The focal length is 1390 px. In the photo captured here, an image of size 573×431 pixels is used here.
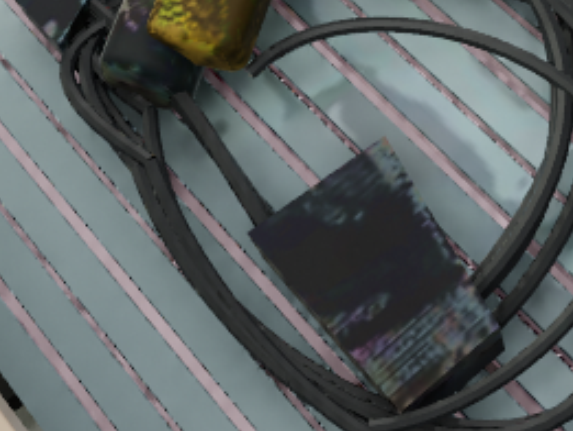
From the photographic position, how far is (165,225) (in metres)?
0.514

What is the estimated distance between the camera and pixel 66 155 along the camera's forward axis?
56.3 cm

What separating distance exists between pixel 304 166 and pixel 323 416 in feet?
0.334

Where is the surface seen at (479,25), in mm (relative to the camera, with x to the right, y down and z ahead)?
(74, -73, 545)

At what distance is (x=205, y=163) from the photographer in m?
0.548

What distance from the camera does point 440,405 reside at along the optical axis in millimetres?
462

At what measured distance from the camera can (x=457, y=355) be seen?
0.466 meters

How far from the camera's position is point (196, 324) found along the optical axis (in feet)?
1.712

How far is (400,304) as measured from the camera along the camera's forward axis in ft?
1.564

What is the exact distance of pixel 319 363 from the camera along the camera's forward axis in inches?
19.91

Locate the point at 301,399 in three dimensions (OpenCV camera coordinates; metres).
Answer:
(0.005, 0.063, 0.481)
